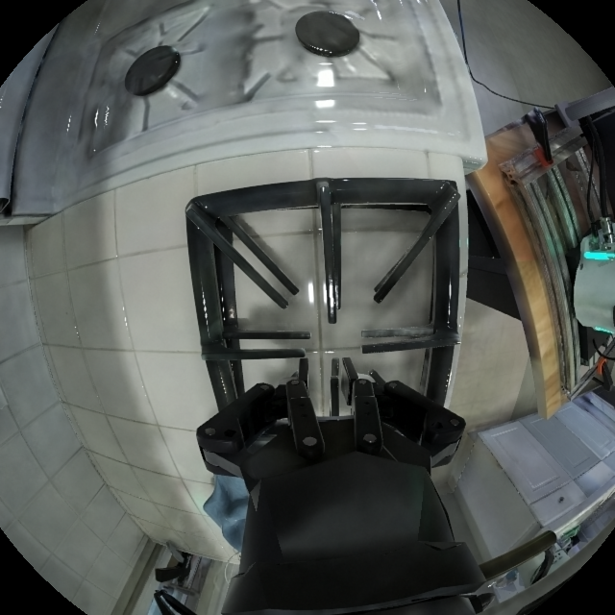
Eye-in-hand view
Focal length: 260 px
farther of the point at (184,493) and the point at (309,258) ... point at (184,493)
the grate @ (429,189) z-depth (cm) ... 18
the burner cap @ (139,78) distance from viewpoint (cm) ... 19
